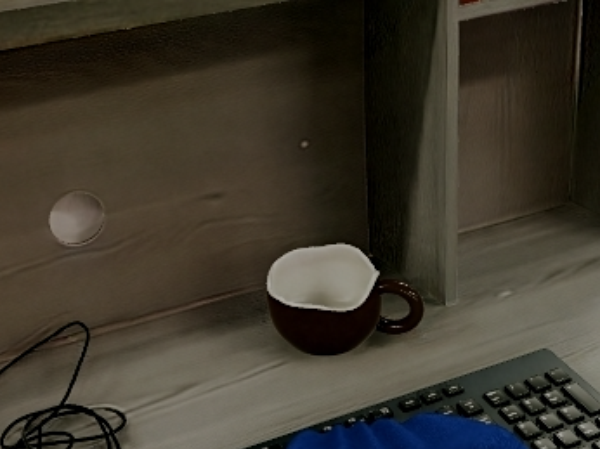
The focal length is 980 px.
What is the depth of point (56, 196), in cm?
87.2
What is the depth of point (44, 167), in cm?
85.7
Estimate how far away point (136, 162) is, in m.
0.89
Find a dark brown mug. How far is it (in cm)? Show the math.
Pixel: (344, 281)
Edge pixels: (270, 318), (387, 279)
Apparent span = √((387 - 270)² + (318 - 279)²) = 123 px
Physical span ≈ 10.7 cm
Distance = focal length · physical span / apparent span = 980 · 10.7 / 123 = 85.3 cm
